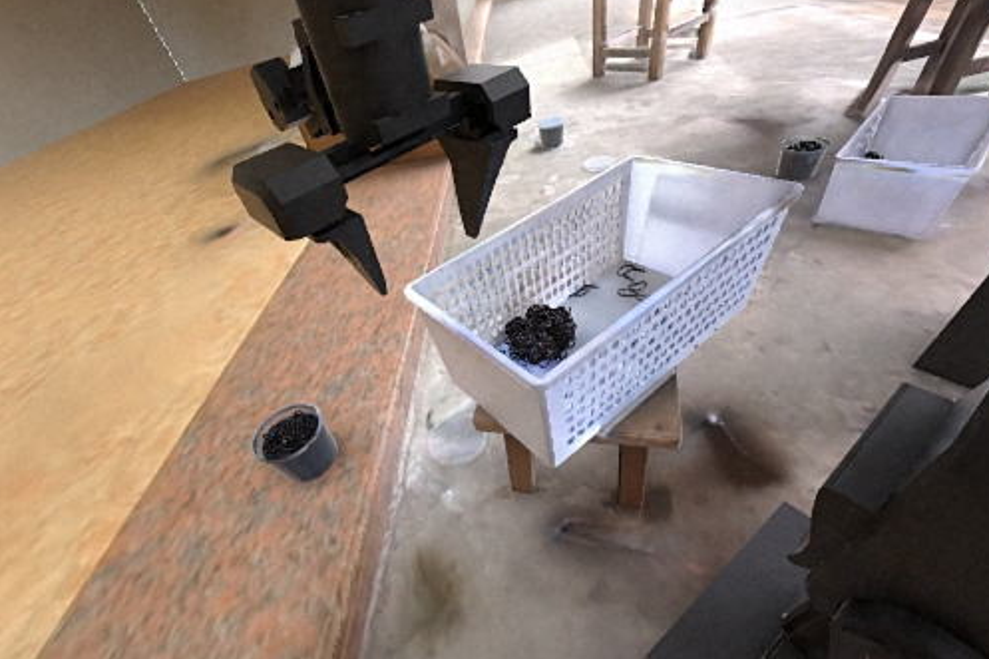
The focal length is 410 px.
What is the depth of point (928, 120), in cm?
72.9
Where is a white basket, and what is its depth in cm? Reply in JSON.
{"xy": [709, 237], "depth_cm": 38.7}
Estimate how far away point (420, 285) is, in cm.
33.0
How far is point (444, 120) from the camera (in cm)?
25.7
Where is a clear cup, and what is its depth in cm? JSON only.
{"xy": [319, 446], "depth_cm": 43.9}
